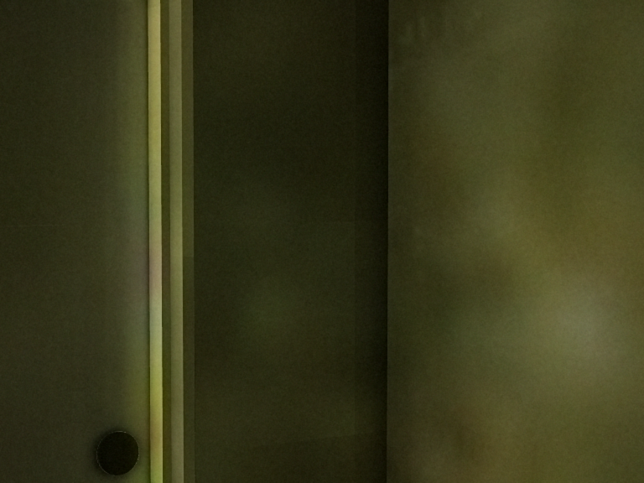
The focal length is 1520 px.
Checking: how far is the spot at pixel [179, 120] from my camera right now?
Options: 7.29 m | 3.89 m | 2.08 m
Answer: 2.08 m
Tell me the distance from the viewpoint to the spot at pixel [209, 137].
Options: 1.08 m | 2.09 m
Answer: 2.09 m
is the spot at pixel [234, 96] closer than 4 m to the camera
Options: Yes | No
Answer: Yes
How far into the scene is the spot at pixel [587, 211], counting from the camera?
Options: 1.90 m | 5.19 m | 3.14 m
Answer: 1.90 m
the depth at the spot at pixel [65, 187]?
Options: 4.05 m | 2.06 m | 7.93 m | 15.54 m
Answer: 2.06 m
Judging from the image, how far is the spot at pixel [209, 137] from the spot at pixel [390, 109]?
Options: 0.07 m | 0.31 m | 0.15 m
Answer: 0.31 m
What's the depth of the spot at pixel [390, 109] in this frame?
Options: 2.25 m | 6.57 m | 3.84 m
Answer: 2.25 m
